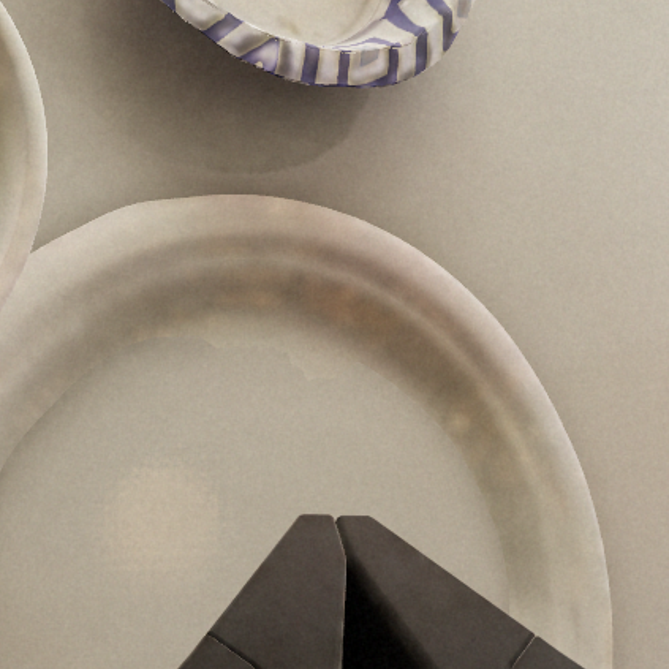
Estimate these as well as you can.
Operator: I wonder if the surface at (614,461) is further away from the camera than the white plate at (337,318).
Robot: yes
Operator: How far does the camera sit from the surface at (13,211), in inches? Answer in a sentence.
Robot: It's 5.3 in away.
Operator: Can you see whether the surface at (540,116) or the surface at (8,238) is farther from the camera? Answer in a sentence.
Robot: The surface at (540,116) is the farther one.
